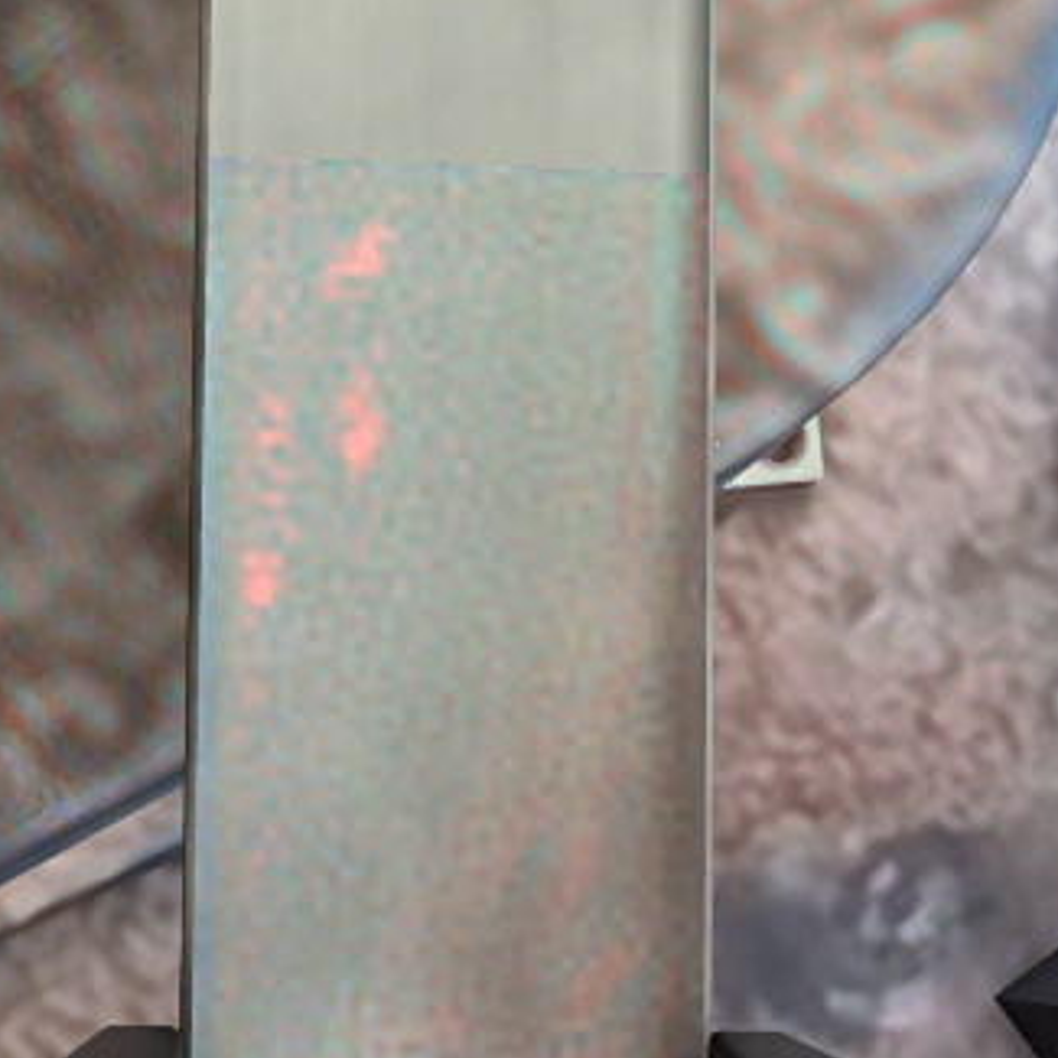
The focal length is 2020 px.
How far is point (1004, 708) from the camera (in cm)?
60.7
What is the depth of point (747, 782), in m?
0.598
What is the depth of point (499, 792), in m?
0.106
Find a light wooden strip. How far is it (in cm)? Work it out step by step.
Pixel: (415, 760)
Edge pixels: (186, 691), (712, 695)
Apparent size = sqrt((712 - 186)**2 + (695 - 691)**2) = 526 px
True size ~ 2.8 cm
Distance = focal length * true size / apparent size = 2020 * 2.8 / 526 = 10.8 cm
